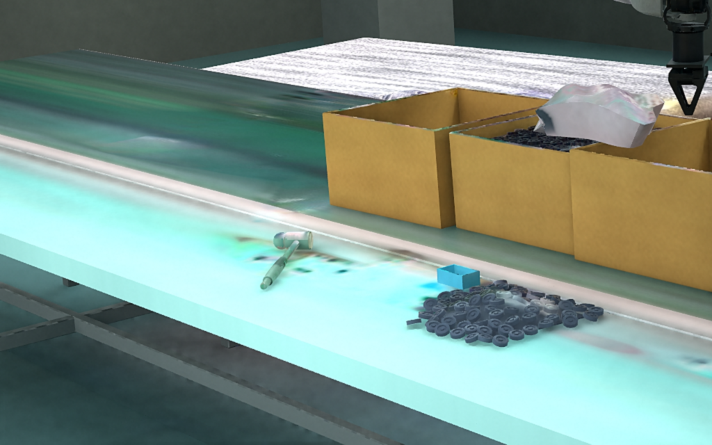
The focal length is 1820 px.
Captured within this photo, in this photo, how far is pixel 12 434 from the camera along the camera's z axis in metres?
4.35

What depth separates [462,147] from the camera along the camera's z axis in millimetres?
3055

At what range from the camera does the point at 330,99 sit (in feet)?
14.54

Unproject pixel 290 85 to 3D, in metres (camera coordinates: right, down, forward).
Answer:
(-0.166, -0.350, 4.659)

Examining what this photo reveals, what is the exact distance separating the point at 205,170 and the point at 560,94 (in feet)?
3.35

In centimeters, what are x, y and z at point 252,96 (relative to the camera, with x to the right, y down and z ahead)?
(-25.7, -31.2, 453.3)

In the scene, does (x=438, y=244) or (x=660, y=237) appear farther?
(x=438, y=244)

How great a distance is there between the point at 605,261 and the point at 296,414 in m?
1.18

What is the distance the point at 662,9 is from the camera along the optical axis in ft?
11.06

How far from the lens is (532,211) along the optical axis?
2.95 meters

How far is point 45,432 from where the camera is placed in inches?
170.94

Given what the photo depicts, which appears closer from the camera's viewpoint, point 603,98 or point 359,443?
point 603,98

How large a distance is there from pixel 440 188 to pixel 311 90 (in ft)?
4.96

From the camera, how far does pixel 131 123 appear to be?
428.5 cm

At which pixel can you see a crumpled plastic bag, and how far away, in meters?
(576,117), 2.886 meters

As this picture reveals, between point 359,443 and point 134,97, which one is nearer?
point 359,443

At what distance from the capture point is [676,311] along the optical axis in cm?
258.0

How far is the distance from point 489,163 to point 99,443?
1.61m
